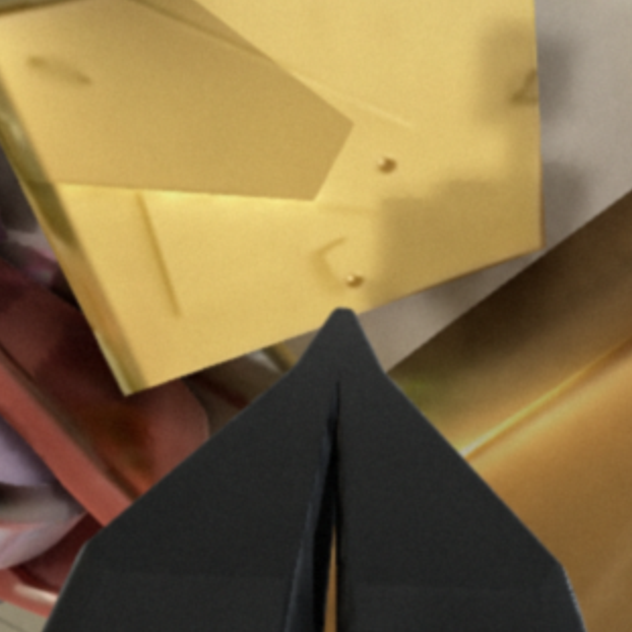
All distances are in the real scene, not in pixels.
straight-line distance pixel [94, 57] to pixel [584, 582] - 26.3 cm
greater camera distance (pixel [94, 57], pixel [370, 275]) - pixel [370, 275]
pixel [322, 230] z-depth - 23.5 cm
closer to camera (pixel [584, 582] vs pixel [529, 582]) - pixel [529, 582]
est. distance pixel [370, 275] to pixel [529, 582] - 21.3 cm
farther item, pixel [387, 70] vs pixel [352, 346] - pixel [387, 70]
